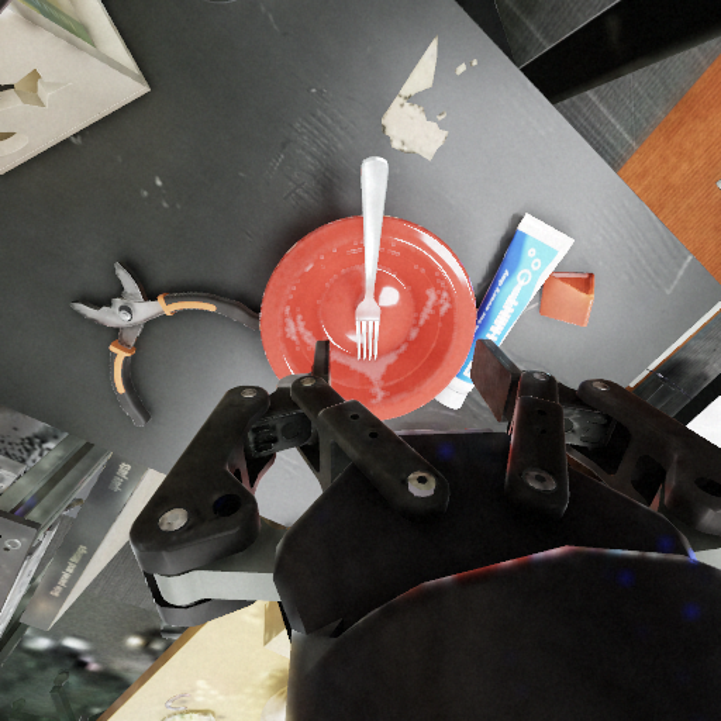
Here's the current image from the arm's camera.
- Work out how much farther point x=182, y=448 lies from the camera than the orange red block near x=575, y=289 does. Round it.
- Approx. 0.08 m.
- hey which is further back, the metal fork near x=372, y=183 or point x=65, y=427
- Point x=65, y=427.
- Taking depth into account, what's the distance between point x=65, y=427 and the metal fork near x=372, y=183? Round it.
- Approx. 0.39 m.
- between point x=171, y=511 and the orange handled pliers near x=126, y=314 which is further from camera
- The orange handled pliers near x=126, y=314.
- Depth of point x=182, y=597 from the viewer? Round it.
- Approx. 0.07 m.
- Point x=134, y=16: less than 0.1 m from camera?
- No.
